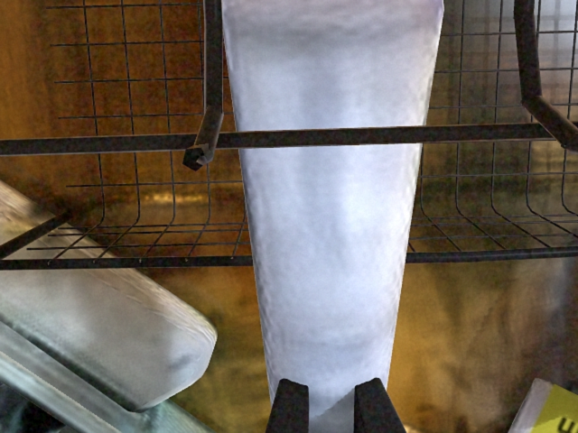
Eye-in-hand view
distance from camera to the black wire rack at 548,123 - 20 millimeters.
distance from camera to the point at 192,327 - 208 millimeters.
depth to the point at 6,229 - 196 millimeters.
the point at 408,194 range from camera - 91 millimeters.
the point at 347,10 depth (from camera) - 83 millimeters.
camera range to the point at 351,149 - 87 millimeters.
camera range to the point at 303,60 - 84 millimeters.
